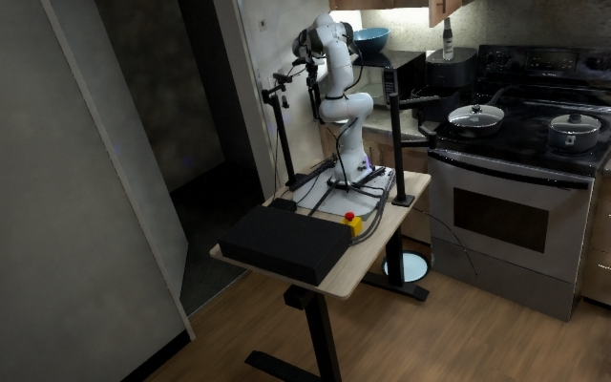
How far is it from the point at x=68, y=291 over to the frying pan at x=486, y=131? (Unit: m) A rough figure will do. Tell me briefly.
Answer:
That's roughly 2.1 m.
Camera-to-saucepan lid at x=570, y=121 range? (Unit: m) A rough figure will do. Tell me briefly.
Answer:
1.9 m.
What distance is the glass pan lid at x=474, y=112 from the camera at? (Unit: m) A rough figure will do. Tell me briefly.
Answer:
Somewhere near 2.2 m.
